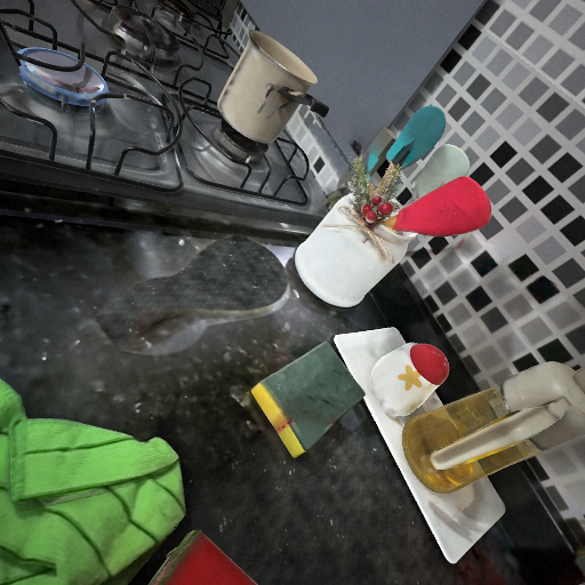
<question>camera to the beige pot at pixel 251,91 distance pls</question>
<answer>51.0 centimeters</answer>
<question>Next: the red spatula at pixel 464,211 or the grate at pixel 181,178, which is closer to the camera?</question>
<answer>the red spatula</answer>
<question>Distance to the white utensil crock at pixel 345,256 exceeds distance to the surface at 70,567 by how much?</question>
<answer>24.9 centimeters</answer>
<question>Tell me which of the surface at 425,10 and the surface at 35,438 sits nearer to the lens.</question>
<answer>the surface at 35,438</answer>
